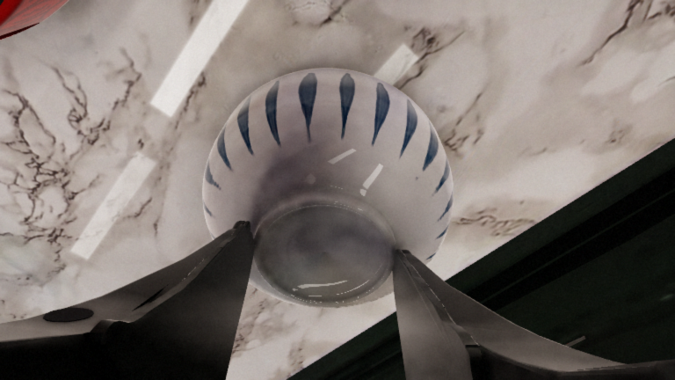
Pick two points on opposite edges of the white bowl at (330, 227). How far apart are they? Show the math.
Physical span ≈ 8.7 cm
Edges: (250, 94), (393, 265)
Span in pixels = sqrt((393 - 250)^2 + (265 - 94)^2) = 223 px
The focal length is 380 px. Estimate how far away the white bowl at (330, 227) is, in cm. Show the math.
Distance from the camera = focal length * physical span / span in pixels = 380 * 8.7 / 223 = 14.8 cm
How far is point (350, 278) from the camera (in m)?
0.155
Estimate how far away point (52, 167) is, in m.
0.187
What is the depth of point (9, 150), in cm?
18.2
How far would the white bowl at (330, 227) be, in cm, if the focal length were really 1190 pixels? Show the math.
Distance from the camera = focal length * physical span / span in pixels = 1190 * 8.7 / 223 = 46.4 cm
